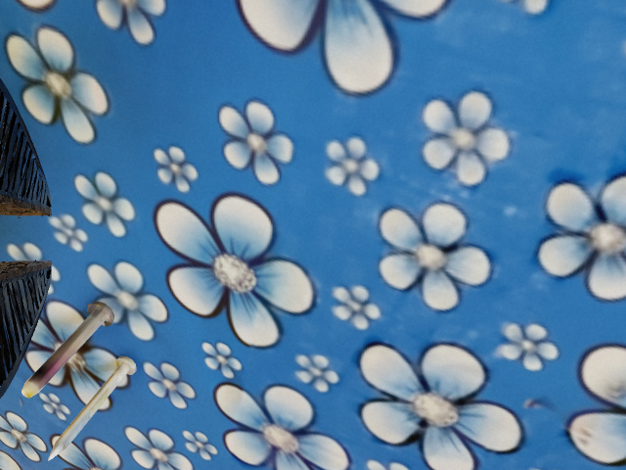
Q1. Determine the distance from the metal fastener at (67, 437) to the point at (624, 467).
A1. Close to 18.9 centimeters.

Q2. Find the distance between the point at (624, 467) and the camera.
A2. About 21.8 centimeters from the camera.

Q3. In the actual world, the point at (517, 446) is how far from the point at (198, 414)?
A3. Just about 13.0 centimeters.

